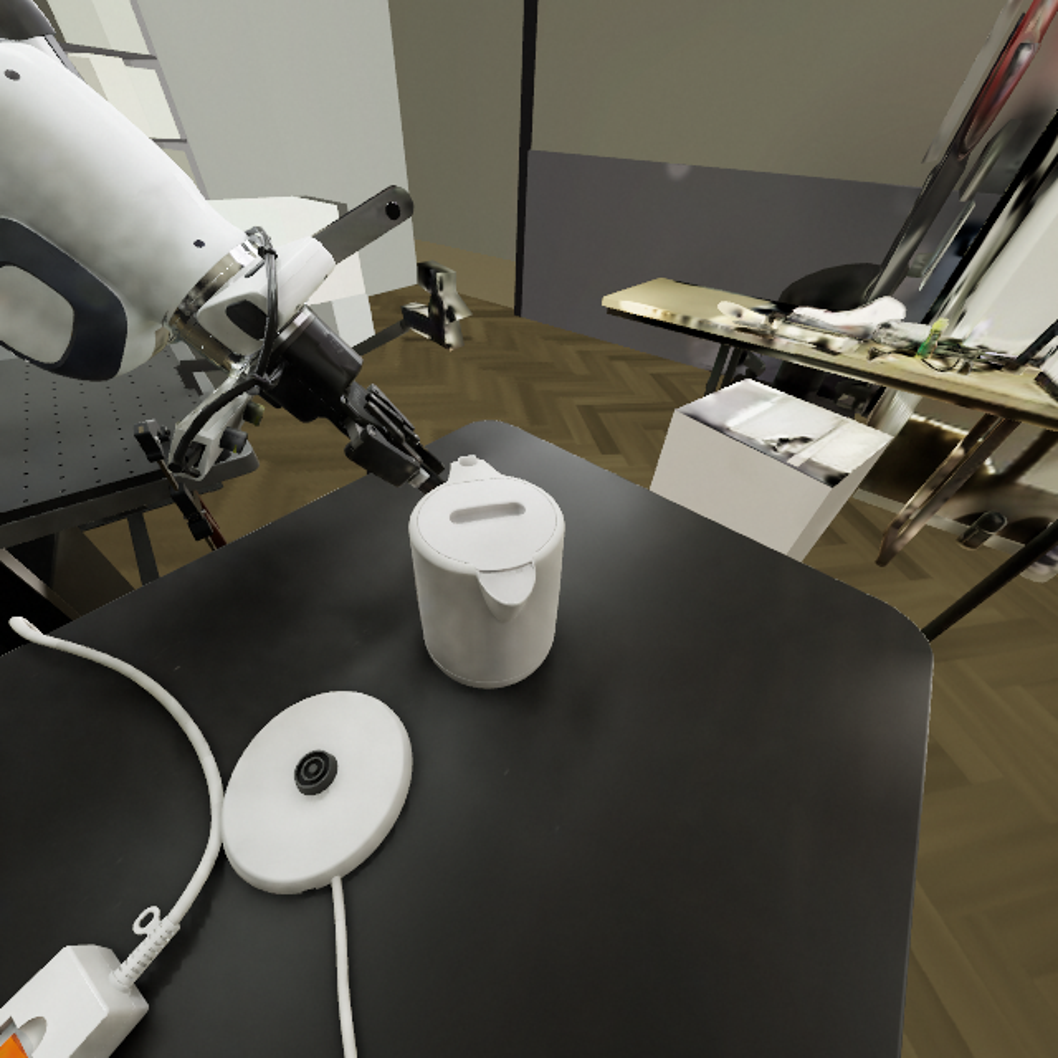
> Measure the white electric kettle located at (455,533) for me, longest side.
Approximately 20 centimeters
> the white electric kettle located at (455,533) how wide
Approximately 12 centimeters
